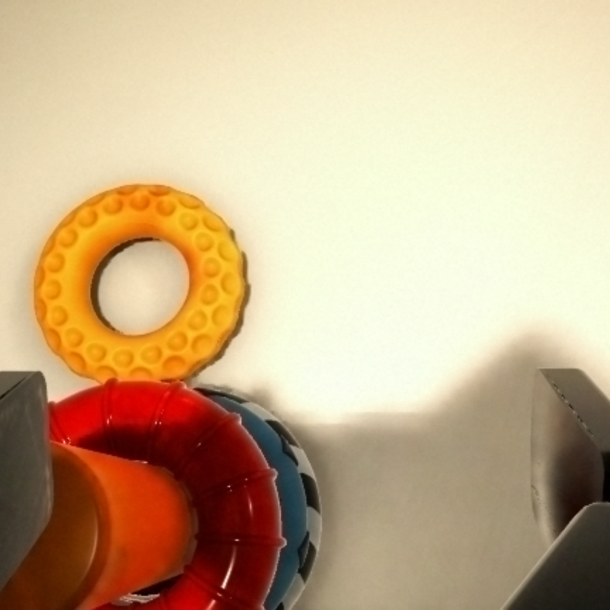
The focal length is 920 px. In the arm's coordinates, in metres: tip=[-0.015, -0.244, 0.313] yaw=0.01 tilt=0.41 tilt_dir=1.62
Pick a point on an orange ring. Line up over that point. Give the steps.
Orange ring: at (98, 345)
Spot straight below the gripper: (347, 479)
Offset right in the picture ~ -0.098 m
Offset up in the picture ~ 0.052 m
Picture right, in the arm's axes = (cos(yaw), sin(yaw)) = (cos(0.01), sin(0.01)) = (1.000, 0.010)
Picture up, in the arm's axes = (-sin(yaw), cos(yaw)) = (-0.010, 1.000)
Move = offset right * picture right + offset up * picture up = -0.098 * (1.000, 0.010) + 0.052 * (-0.010, 1.000) = (-0.099, 0.051) m
Target = tip + move = (-0.015, -0.244) + (-0.099, 0.051) = (-0.114, -0.193) m
Distance to move = sqrt((-0.099)**2 + 0.051**2) = 0.111 m
Lined up already (within 0.02 m)? 0.111 >= 0.02, so no
